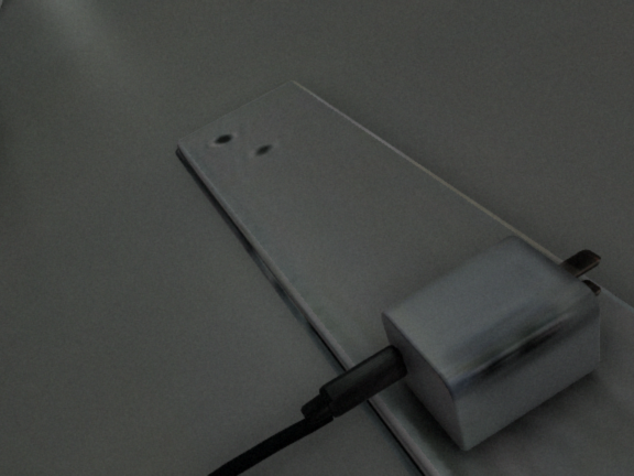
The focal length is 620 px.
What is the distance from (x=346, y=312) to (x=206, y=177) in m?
0.132

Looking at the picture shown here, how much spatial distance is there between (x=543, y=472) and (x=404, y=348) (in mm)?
47

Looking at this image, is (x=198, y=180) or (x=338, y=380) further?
(x=198, y=180)

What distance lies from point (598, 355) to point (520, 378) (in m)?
0.028

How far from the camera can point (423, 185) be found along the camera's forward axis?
0.878 feet

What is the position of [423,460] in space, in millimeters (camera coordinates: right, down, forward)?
(30, 62, 177)

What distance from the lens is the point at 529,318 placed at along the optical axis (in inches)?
6.33

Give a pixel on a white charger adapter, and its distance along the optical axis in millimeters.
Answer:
(477, 364), 156 millimeters

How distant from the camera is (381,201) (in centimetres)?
26.8

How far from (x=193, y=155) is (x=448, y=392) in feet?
0.752

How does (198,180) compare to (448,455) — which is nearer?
(448,455)

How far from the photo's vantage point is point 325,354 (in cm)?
22.2

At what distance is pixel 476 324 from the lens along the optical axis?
16.4cm

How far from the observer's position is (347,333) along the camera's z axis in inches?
8.60

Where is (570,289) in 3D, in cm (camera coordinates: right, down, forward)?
(6.5, 1.3, 16.4)

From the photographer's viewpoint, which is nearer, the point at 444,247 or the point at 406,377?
the point at 406,377

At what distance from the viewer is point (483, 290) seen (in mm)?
172

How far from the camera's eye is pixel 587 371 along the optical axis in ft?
0.584
